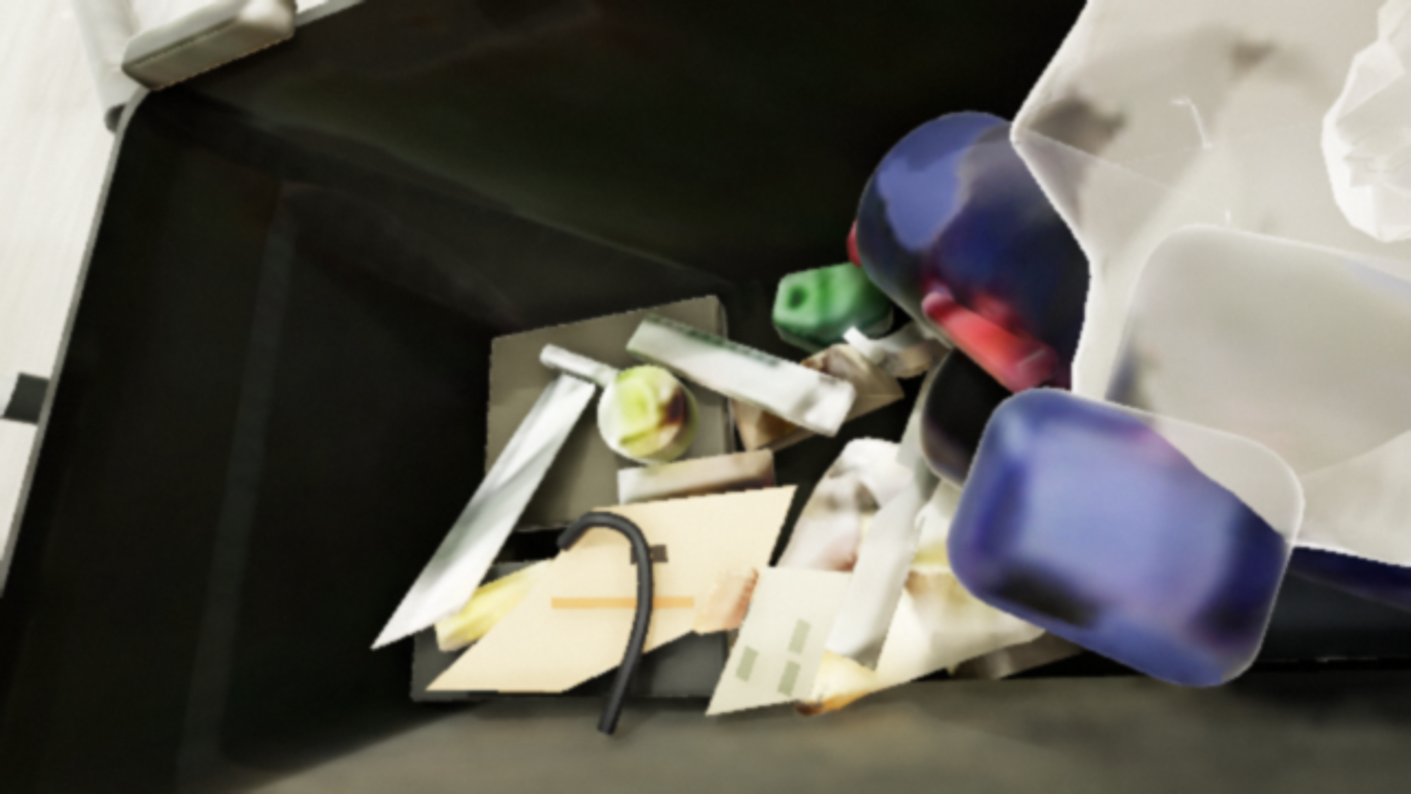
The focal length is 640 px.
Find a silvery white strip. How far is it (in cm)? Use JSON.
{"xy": [481, 545], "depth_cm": 19.4}
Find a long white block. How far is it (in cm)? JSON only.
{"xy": [717, 360], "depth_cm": 20.6}
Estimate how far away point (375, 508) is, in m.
0.197
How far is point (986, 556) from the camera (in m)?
0.093
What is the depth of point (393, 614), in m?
0.197
